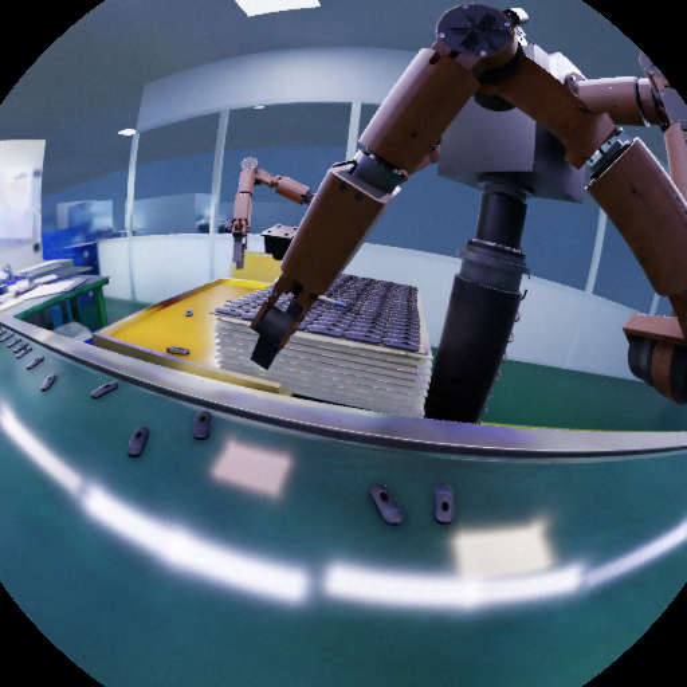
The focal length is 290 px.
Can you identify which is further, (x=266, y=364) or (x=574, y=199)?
(x=574, y=199)

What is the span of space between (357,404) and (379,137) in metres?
0.37

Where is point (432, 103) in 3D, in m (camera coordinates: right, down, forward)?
(0.051, -0.137, 0.119)

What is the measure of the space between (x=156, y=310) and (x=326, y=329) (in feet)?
1.98

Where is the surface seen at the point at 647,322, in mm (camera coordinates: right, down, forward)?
(297, -20, 168)

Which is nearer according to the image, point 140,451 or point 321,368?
point 140,451

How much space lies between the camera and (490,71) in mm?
110

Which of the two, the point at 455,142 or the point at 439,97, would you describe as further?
the point at 455,142

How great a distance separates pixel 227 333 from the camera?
0.45 meters

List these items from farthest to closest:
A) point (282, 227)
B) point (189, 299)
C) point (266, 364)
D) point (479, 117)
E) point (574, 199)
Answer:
point (189, 299)
point (479, 117)
point (574, 199)
point (266, 364)
point (282, 227)

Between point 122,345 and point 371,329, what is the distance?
510 mm

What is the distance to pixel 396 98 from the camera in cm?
12.5

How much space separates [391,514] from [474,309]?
16.26 inches

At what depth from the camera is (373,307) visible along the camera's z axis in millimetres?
566

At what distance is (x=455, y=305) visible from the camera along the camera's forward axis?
560 millimetres

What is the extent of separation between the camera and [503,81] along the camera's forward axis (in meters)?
0.11

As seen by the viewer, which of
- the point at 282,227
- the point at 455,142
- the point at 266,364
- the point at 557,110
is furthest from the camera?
the point at 455,142

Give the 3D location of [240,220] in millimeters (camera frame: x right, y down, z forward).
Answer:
(-274, -327, 687)

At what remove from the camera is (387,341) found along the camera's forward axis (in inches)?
16.19

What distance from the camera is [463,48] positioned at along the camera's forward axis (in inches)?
3.76

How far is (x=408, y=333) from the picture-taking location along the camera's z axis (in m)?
0.46

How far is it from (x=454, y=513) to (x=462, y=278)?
1.436 feet

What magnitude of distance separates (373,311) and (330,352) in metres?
0.15
